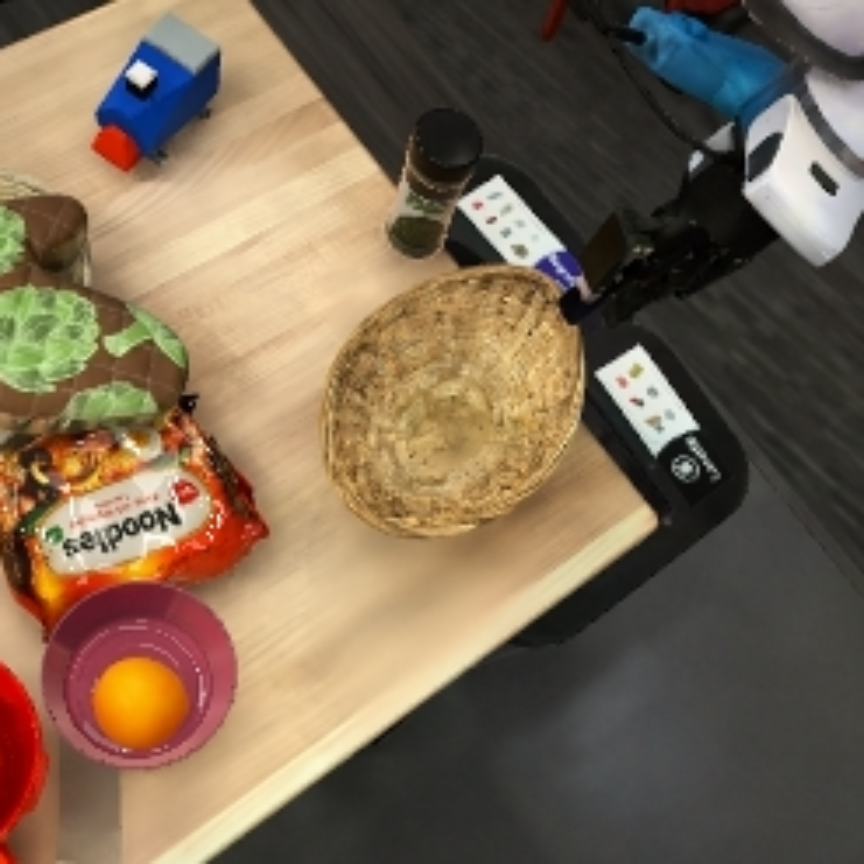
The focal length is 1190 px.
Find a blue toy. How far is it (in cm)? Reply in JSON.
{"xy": [148, 120], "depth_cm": 87.0}
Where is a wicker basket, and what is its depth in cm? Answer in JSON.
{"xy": [438, 404], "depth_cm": 88.5}
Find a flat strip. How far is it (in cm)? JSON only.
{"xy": [96, 855], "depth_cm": 73.7}
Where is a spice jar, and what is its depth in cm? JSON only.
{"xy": [421, 229], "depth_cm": 88.9}
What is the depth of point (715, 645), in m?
1.961
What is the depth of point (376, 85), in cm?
220.1
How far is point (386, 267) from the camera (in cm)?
92.2
